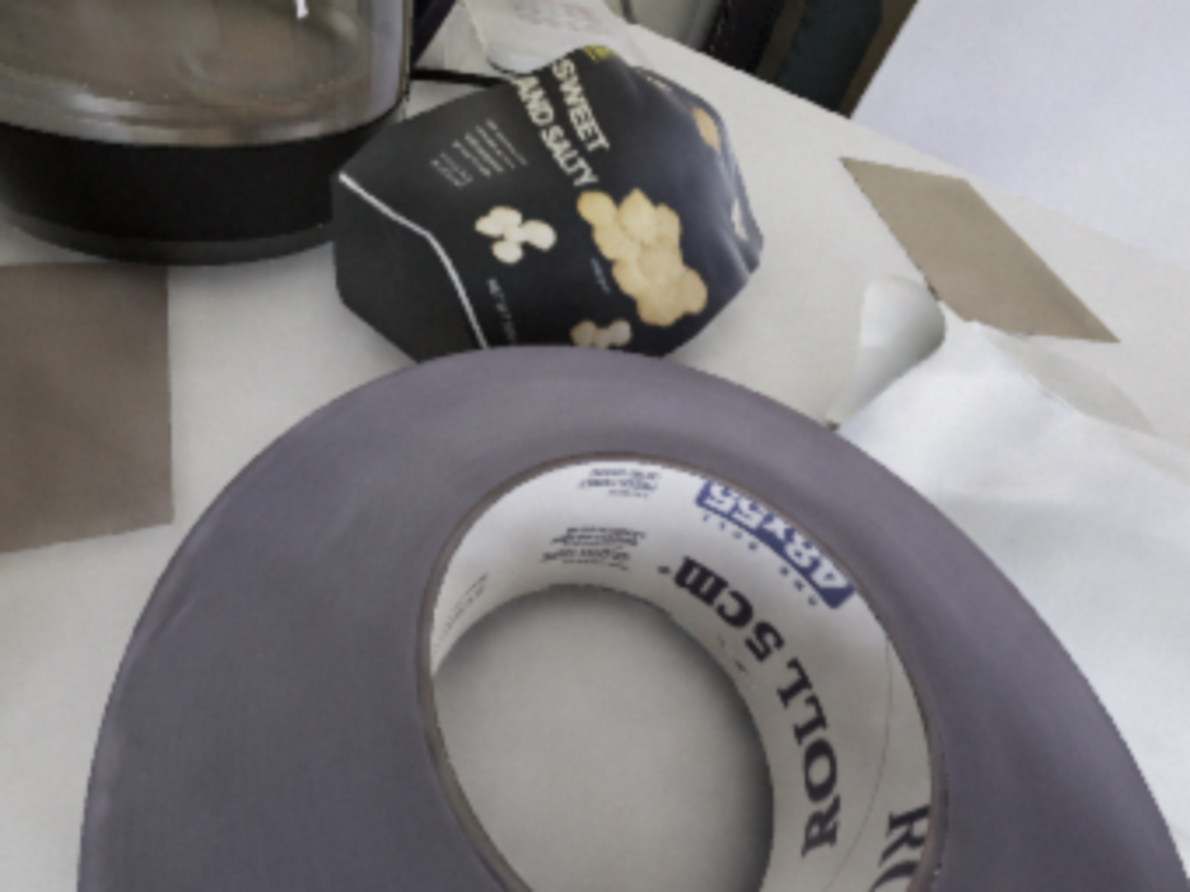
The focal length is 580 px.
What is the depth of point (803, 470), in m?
0.124
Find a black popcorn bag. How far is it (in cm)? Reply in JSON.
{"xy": [610, 222], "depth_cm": 18.0}
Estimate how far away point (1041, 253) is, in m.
0.357
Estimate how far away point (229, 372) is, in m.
0.173
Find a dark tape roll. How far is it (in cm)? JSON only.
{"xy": [225, 781], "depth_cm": 6.5}
